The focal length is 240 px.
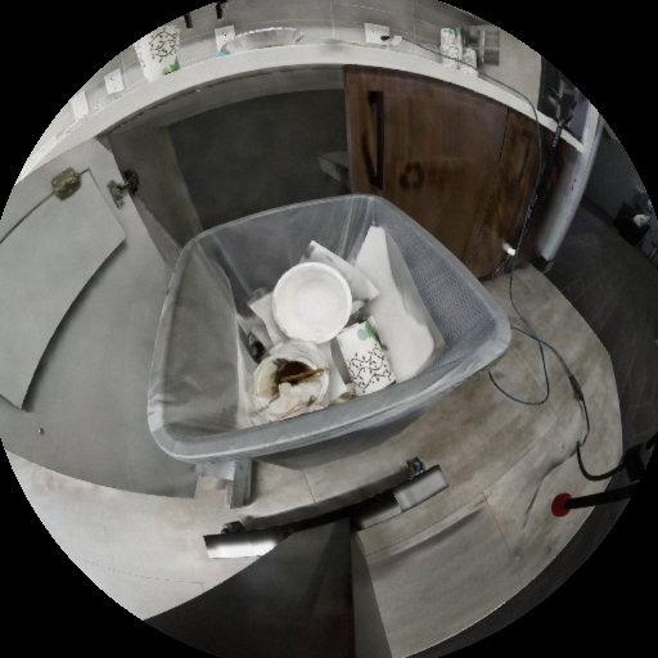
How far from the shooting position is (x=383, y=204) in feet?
1.266

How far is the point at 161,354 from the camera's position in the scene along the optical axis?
0.711 ft

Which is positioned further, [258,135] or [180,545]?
[258,135]

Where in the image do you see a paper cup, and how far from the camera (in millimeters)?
(359,348), 396 millimeters

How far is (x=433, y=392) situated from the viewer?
0.580 feet

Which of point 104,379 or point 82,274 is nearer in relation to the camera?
point 82,274

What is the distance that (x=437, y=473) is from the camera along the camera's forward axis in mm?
449

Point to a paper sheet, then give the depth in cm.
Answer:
(372,275), 45.3 cm

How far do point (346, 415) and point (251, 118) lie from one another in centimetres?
102.4

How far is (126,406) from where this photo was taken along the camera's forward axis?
31.6 centimetres

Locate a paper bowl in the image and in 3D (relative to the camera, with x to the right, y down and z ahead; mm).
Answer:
(301, 311), at (-59, -37, 503)

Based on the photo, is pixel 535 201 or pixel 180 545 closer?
pixel 180 545

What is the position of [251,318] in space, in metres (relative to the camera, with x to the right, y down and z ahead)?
(-0.184, -0.026, 0.545)

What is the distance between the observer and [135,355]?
353 mm

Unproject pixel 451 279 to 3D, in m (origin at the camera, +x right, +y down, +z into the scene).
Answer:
(0.158, -0.064, 0.275)

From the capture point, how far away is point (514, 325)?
856 mm

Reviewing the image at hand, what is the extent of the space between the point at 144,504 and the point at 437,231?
4.445ft

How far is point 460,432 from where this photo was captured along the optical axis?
63.2 cm

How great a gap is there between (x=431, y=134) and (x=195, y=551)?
1.317 m

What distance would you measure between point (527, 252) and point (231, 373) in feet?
4.745
